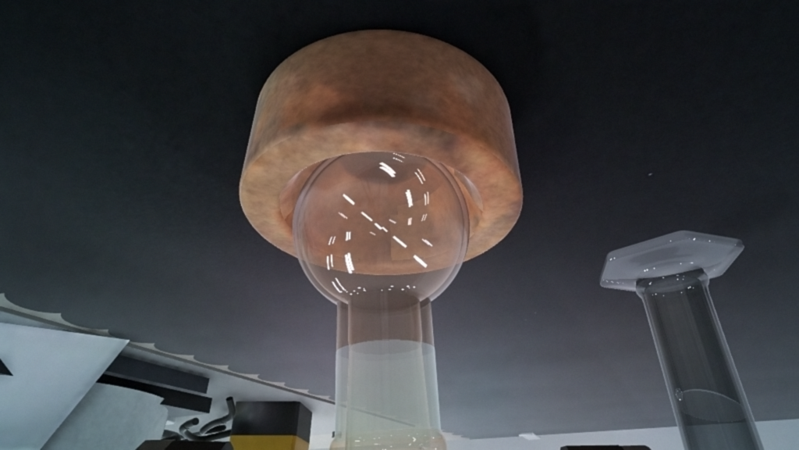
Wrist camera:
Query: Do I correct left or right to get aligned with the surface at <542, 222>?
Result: That's right.
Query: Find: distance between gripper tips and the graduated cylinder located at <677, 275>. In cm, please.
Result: Estimated at 17 cm.
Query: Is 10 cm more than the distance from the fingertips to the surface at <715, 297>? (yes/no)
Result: No
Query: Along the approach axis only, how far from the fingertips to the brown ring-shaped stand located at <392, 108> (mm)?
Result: 18 mm in the pointing direction.
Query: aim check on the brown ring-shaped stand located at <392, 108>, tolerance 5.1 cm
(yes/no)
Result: No
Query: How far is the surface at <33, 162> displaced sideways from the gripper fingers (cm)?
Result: Something like 13 cm left.
